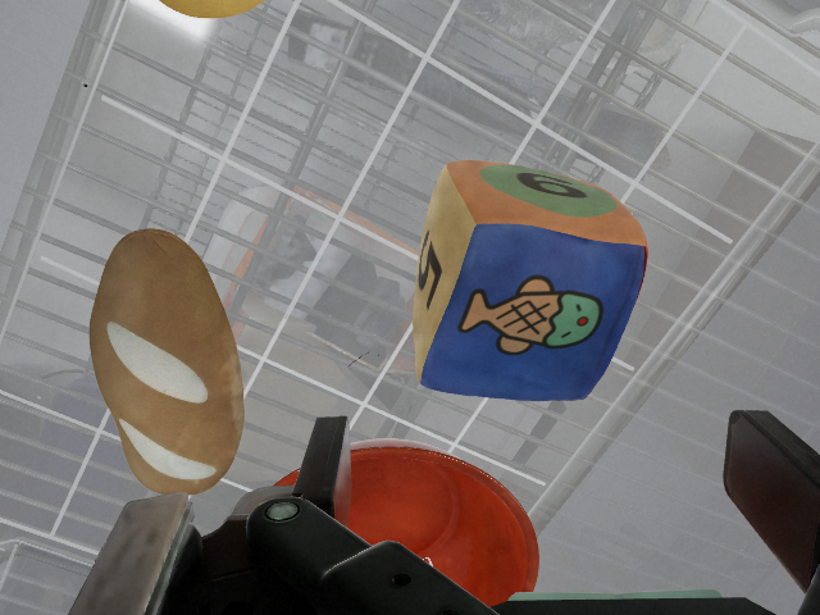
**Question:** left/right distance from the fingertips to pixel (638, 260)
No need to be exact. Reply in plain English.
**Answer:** Measured sideways from the fingers, the position of pixel (638, 260) is 6 cm to the right.

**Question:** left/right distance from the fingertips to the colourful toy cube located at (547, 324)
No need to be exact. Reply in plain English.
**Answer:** Measured sideways from the fingers, the position of the colourful toy cube located at (547, 324) is 2 cm to the right.

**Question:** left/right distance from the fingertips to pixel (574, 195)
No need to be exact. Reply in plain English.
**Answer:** Measured sideways from the fingers, the position of pixel (574, 195) is 4 cm to the right.

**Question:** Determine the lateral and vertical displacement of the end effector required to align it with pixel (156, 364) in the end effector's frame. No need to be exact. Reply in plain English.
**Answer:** To center pixel (156, 364) on the tool axis, the gripper moves 14 cm to the left and 3 cm down.

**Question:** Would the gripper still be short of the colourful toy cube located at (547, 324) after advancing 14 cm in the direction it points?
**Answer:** no

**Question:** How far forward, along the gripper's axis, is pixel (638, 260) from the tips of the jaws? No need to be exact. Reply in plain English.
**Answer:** In the pointing direction, the distance still to close between the jaws and pixel (638, 260) is 10 cm.

